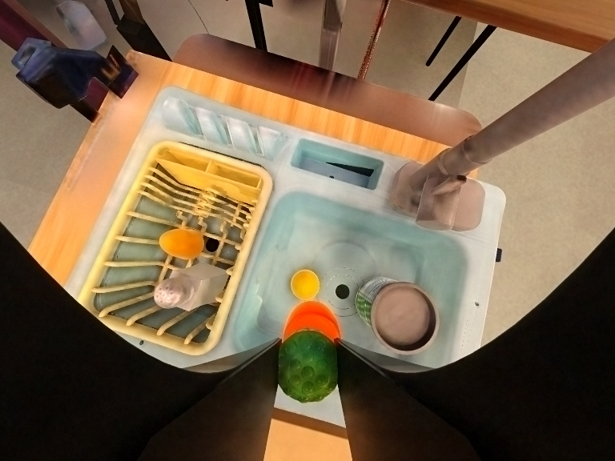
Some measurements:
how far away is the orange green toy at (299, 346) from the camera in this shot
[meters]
Approx. 0.088 meters.
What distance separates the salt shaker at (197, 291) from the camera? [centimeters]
Approx. 16.9 centimeters.
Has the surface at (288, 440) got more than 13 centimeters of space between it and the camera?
Yes.
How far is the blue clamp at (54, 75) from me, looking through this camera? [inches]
Approx. 8.7 inches.
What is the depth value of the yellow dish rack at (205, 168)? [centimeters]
Approx. 21.5 centimeters.
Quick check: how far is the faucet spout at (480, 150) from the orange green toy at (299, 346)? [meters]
Approx. 0.157 meters.
